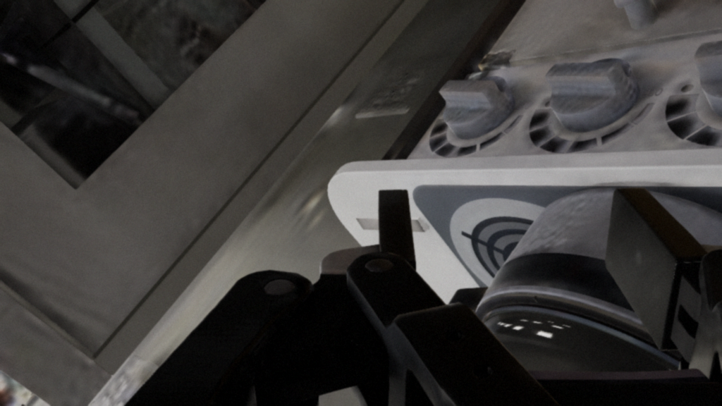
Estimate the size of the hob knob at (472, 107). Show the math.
Real span: about 4.0 cm
Edges: (443, 112), (515, 100)
Apparent span = sqrt((515 - 443)^2 + (112 - 100)^2) = 73 px
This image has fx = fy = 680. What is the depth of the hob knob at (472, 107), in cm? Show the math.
Distance = focal length * real span / apparent span = 680 * 4.0 / 73 = 37.3 cm
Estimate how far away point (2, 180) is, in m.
0.571
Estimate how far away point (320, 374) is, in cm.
11.9
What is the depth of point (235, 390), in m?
0.094
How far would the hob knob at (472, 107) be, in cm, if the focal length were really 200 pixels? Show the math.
Distance = focal length * real span / apparent span = 200 * 4.0 / 73 = 11.0 cm
